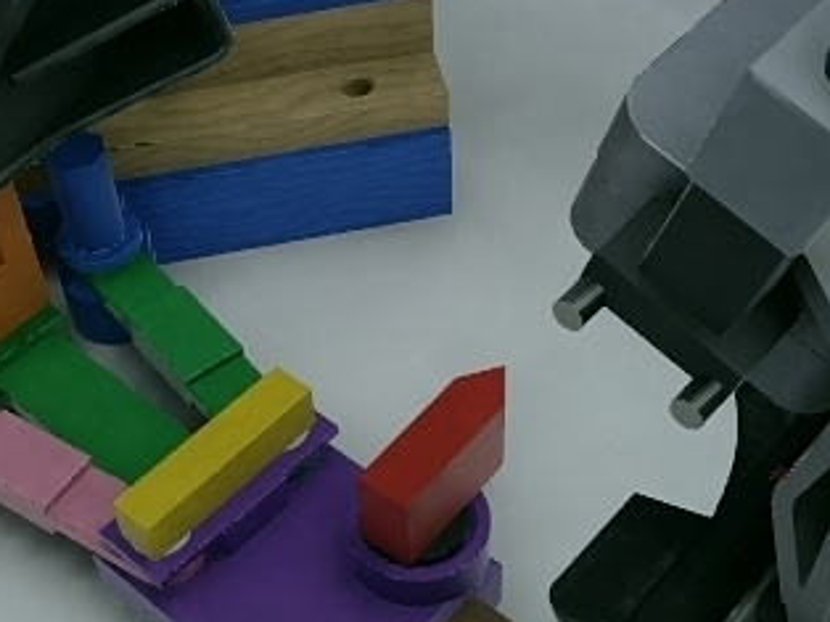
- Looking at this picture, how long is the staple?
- 2.2 in.
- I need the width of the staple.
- That'd be about 0.7 in.
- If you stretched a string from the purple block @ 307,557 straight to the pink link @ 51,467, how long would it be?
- Just about 2.7 in.
